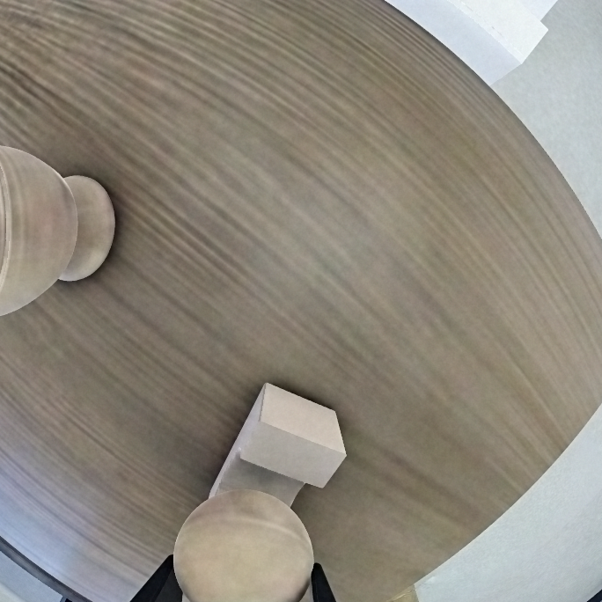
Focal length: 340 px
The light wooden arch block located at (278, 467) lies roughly 1.4 in from the fingertips.
